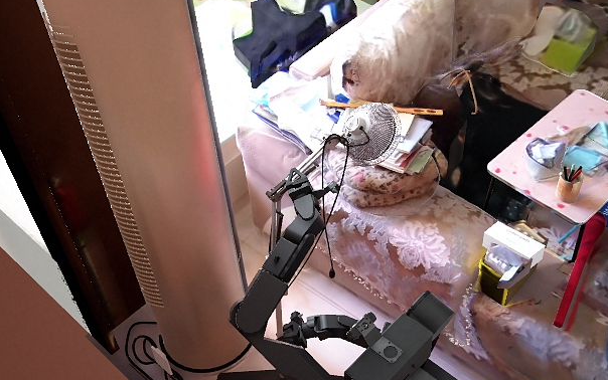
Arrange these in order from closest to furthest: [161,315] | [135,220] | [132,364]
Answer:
[135,220] → [161,315] → [132,364]

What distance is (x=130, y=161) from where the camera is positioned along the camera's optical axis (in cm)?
210.8

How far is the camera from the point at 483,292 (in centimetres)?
257.6

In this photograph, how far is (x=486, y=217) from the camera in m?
2.689

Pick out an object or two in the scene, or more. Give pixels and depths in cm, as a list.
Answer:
- pale lavender book [411,141]: 269.6 cm
- tan tower air conditioner [138,115]: 198.5 cm
- purple white container [548,153]: 256.4 cm
- tan pen cup [566,182]: 242.7 cm

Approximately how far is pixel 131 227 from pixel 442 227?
106.4 centimetres

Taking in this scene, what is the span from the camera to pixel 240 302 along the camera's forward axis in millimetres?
2016

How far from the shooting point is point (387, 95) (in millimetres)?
2888

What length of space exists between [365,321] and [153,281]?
2.578ft

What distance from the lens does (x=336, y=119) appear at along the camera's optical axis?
2.795 metres

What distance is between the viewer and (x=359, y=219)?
2.717 metres

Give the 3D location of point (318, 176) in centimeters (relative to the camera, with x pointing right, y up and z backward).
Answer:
(5.4, 5.1, -282.2)

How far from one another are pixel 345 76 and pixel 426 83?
36.0cm

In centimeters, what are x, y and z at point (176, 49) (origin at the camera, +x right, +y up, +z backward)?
(-32.4, 35.7, -192.2)

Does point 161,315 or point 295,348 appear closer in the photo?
point 295,348

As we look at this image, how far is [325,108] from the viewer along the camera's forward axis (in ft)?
9.292

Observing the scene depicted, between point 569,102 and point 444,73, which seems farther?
point 444,73

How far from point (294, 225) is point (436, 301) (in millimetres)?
498
